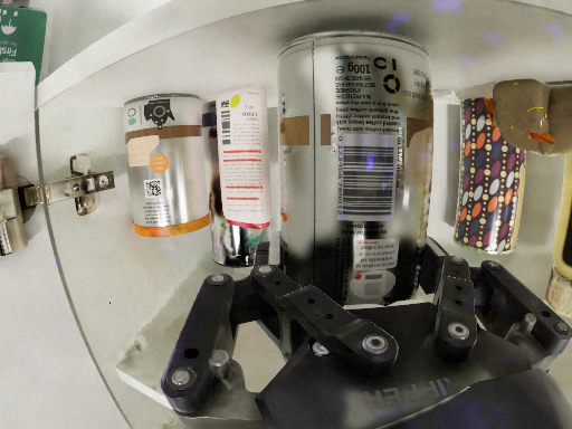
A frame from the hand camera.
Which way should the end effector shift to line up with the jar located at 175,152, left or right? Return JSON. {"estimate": "left"}
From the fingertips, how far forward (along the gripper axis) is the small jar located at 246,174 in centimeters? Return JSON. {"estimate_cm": 7.8}
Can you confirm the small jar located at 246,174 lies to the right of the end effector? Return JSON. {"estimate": false}
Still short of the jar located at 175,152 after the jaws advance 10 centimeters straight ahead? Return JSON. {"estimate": false}
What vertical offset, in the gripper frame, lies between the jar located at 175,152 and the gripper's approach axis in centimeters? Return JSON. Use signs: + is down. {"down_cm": -4.1}
